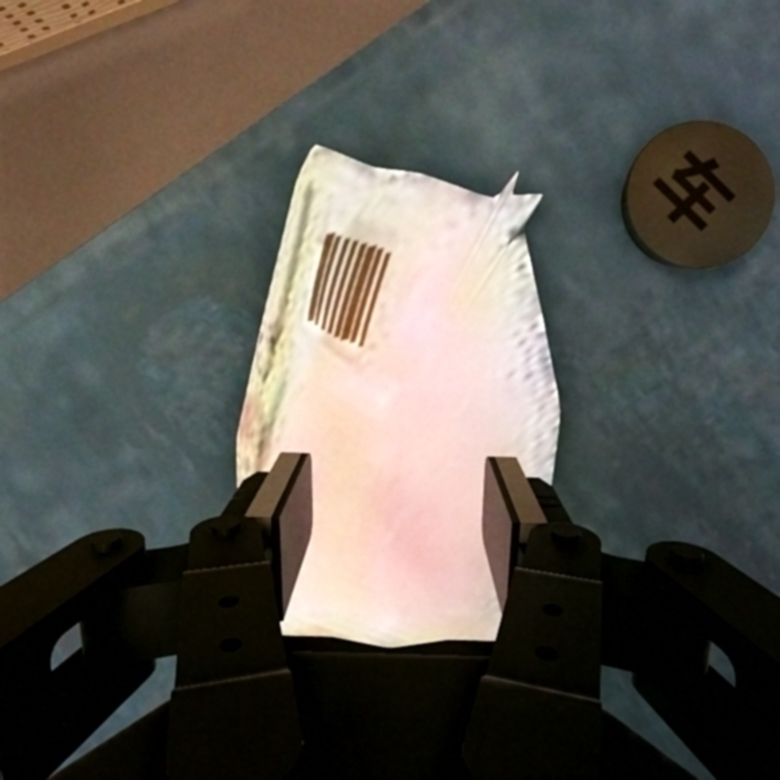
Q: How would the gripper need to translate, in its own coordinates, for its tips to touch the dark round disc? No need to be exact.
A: 11 cm right, 7 cm up and 11 cm forward
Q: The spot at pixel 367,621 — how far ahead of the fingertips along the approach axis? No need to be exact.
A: 6 cm
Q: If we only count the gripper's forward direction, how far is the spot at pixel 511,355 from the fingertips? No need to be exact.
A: 9 cm
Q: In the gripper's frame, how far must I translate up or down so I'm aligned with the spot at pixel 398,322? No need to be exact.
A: 3 cm up
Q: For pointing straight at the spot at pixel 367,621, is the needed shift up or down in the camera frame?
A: down
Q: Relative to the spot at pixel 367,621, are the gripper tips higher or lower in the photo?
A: higher
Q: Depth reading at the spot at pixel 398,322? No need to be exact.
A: 23 cm
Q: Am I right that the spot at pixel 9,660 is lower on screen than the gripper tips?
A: yes
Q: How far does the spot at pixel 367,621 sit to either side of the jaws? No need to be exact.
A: 1 cm left
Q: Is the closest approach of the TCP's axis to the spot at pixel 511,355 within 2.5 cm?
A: no
